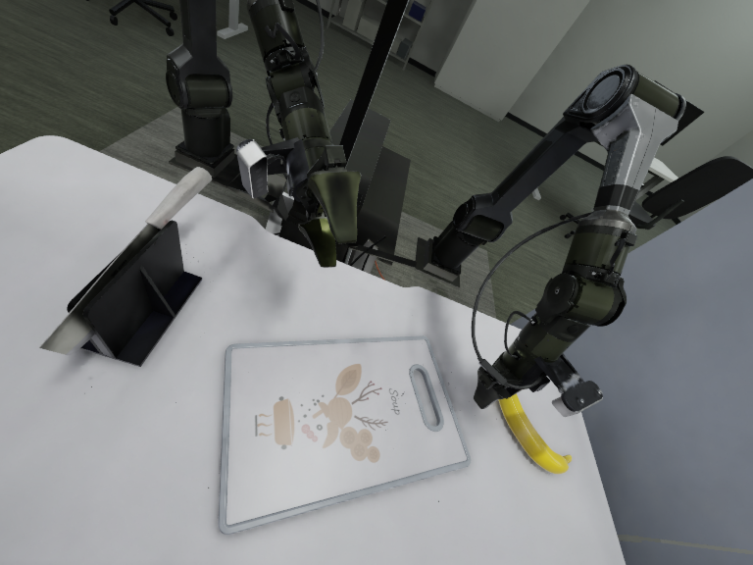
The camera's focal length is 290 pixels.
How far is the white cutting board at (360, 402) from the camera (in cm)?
45.6
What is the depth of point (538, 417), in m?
0.58
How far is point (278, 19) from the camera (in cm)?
33.4
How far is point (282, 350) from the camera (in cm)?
45.8
